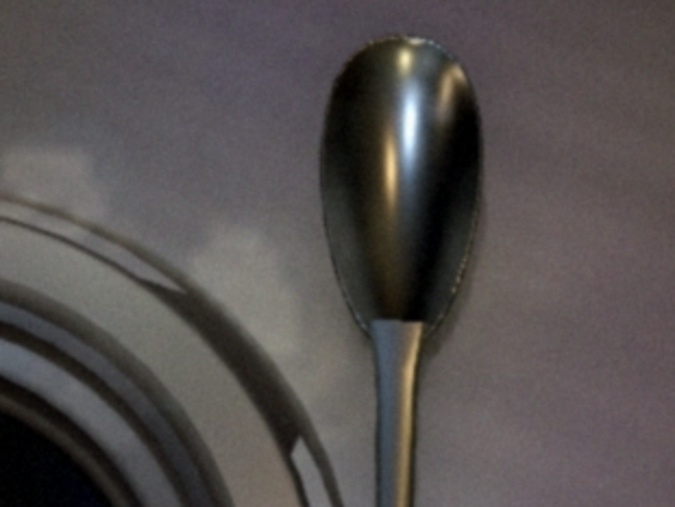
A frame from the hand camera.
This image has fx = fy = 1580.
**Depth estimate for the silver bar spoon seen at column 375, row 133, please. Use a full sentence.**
The camera is separated from the silver bar spoon seen at column 375, row 133 by 19.2 cm.

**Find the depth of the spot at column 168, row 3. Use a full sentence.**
The picture puts the spot at column 168, row 3 at a depth of 20.4 cm.

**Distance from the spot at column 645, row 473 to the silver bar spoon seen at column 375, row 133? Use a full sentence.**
The direct distance between the silver bar spoon seen at column 375, row 133 and the spot at column 645, row 473 works out to 5.1 cm.

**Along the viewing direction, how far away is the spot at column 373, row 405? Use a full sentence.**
The distance from the camera to the spot at column 373, row 405 is 18.1 cm.

